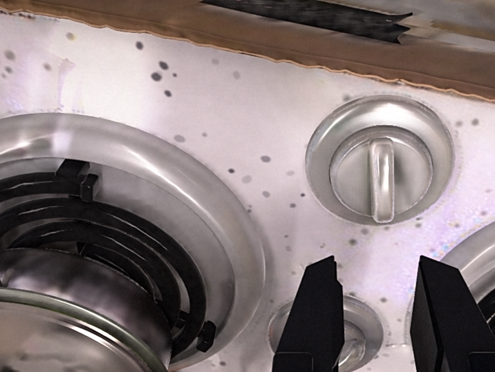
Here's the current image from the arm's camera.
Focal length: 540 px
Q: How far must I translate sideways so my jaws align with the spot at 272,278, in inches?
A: About 1.4 in to the left.
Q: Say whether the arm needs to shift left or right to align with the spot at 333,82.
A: I'm going with left.
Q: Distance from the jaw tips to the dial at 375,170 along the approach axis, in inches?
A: That'd be 1.5 in.
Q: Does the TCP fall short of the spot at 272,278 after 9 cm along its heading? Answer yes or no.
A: no
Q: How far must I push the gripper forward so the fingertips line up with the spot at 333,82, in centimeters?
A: Something like 5.6 cm.
